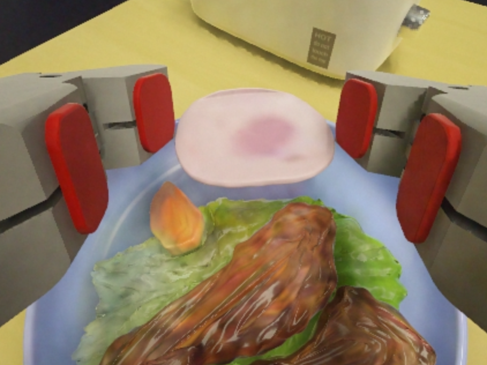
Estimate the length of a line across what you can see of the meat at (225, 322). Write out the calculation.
Actual span ~ 3.9 cm
Opposite edges: (196, 285), (252, 356)
Span in pixels = sqrt((252 - 196)**2 + (356 - 285)**2) = 90 px
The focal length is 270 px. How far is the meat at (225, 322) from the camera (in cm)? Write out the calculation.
Distance from the camera = focal length * actual span / span in pixels = 270 * 3.9 / 90 = 11.7 cm
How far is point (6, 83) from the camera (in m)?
0.070
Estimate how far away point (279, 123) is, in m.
0.152
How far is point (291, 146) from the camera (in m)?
0.143
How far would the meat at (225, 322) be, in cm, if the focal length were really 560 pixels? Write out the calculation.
Distance from the camera = focal length * actual span / span in pixels = 560 * 3.9 / 90 = 24.3 cm
